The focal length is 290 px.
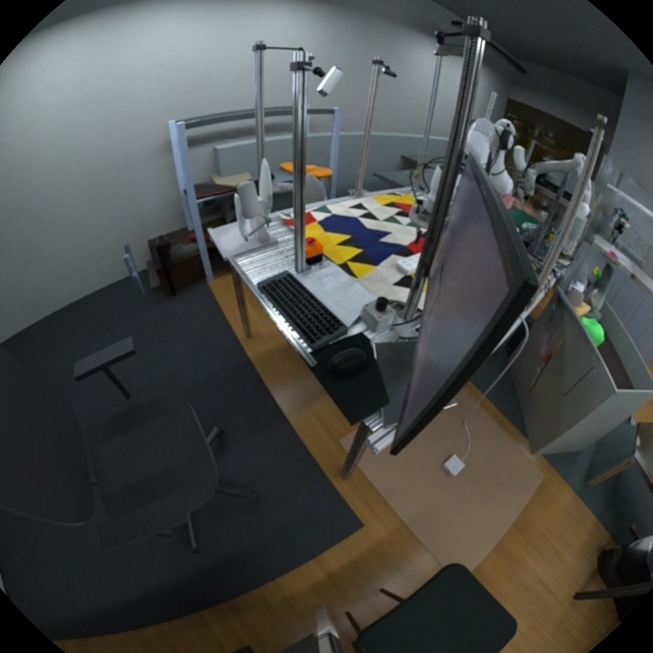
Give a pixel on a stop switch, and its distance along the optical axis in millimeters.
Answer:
(375,318), 821 millimeters

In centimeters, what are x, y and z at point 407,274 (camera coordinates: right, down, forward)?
(31.2, -20.0, 107.1)

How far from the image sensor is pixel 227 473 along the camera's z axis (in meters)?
1.19

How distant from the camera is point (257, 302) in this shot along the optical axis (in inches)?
79.35

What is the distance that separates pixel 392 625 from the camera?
0.49 metres

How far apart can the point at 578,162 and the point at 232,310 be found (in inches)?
108.84

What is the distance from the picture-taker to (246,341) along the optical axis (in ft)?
5.78

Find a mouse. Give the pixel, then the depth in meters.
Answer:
[343,361], 0.723 meters

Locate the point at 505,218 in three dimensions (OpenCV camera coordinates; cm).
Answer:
(18.6, -11.2, 24.6)

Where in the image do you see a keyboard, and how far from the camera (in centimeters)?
[312,326], 83.9 centimeters

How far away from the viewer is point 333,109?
1.75 meters

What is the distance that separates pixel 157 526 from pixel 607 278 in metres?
2.79

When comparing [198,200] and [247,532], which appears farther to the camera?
[198,200]

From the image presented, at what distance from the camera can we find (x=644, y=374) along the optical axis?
86.0 centimetres

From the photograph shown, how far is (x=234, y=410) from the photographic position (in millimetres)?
1426

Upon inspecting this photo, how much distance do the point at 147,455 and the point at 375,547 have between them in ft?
3.28

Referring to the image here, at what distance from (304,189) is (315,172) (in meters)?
1.48

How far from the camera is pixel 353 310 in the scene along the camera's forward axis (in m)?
0.91

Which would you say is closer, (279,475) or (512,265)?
(512,265)

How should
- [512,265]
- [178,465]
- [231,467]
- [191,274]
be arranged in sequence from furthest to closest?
[191,274], [231,467], [178,465], [512,265]
